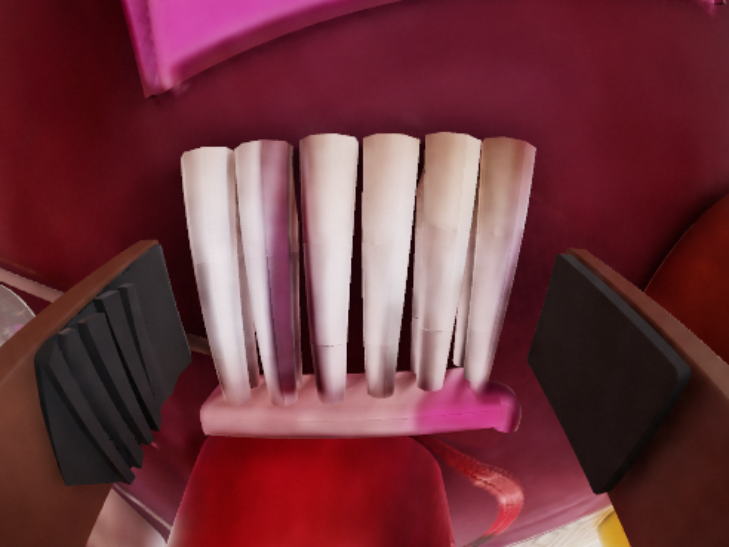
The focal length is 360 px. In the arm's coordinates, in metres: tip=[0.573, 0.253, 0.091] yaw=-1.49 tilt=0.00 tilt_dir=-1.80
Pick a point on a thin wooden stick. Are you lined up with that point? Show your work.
Thin wooden stick: at (8, 279)
Where the gripper would land: (361, 268)
Offset right in the image ≈ -0.116 m
Offset up in the image ≈ -0.001 m
Image right, in the arm's axes = (cos(yaw), sin(yaw)) = (cos(-1.49), sin(-1.49)) = (0.081, -0.997)
Image up, in the arm's axes = (-sin(yaw), cos(yaw)) = (0.997, 0.081)
Move = offset right · image right + offset up · image up = -0.116 · (0.081, -0.997) + (-0.001) · (0.997, 0.081) = (-0.010, 0.116) m
New position = tip + move = (0.573, 0.253) + (-0.010, 0.116) = (0.563, 0.369) m
Distance to move = √((-0.010)² + 0.116²) = 0.116 m
Lined up (within 0.02 m)? 0.116 ≥ 0.02, so no
